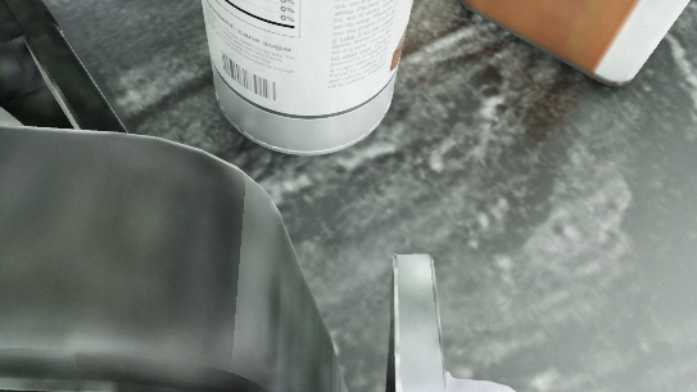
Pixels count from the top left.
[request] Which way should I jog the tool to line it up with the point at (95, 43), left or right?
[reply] left
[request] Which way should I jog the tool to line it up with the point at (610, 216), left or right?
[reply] right
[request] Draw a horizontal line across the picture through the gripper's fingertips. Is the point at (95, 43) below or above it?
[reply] above
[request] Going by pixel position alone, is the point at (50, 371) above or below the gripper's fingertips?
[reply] below
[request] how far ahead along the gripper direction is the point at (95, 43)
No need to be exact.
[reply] approximately 19 cm
